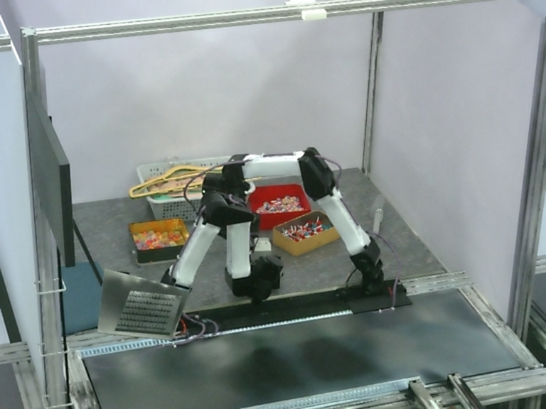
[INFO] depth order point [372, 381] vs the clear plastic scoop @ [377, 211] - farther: the clear plastic scoop @ [377, 211]
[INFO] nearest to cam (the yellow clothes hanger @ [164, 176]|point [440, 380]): point [440, 380]
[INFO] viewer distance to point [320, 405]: 3.46 meters
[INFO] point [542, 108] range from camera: 3.51 meters
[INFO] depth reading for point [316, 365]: 3.61 meters
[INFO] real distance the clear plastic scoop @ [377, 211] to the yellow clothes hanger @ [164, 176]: 0.68 meters
